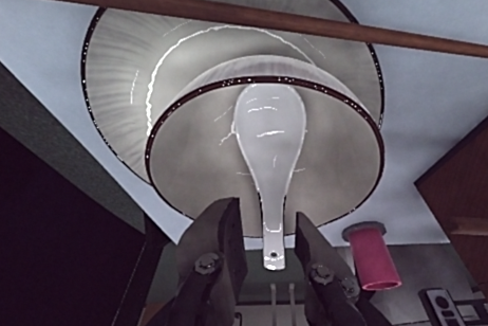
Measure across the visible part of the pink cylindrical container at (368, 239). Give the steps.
Real size ≈ 9.3 cm
Edge pixels: (360, 222), (380, 289)
Size in the image = √((380 − 360)² + (289 − 222)²) = 70 px
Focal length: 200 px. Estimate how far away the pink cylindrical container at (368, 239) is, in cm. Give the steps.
Distance = focal length × real size / size in the image = 200 × 9.3 / 70 = 26.6 cm
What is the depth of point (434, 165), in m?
0.193
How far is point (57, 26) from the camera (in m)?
0.110
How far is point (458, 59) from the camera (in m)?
0.125
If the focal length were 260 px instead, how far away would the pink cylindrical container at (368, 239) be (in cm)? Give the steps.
Distance = focal length × real size / size in the image = 260 × 9.3 / 70 = 34.5 cm
